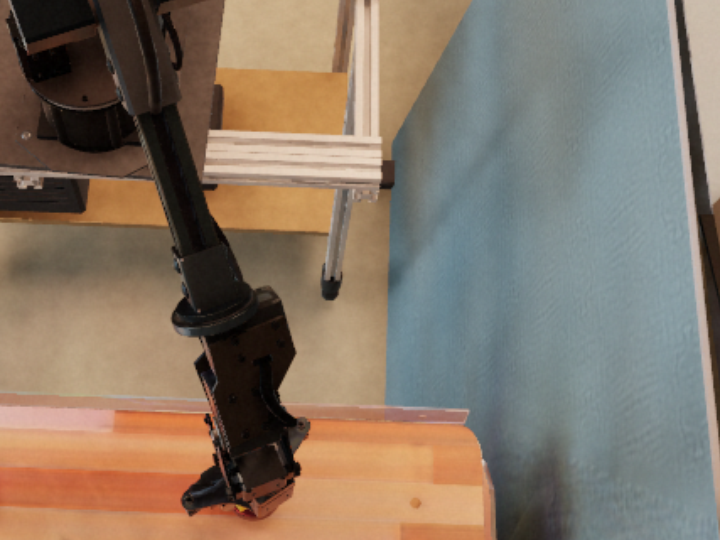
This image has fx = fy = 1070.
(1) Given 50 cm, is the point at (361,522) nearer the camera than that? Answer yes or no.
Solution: No.
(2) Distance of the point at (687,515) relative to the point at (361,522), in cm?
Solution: Approximately 24.1 cm.
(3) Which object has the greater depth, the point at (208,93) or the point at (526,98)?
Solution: The point at (526,98).
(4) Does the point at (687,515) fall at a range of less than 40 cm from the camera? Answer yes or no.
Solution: No.
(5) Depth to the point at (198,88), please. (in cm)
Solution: Approximately 87.9 cm.
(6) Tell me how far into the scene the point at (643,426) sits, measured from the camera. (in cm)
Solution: Approximately 75.1 cm.
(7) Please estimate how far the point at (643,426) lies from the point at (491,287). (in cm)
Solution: Approximately 35.0 cm.
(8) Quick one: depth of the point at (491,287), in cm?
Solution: Approximately 108.3 cm.
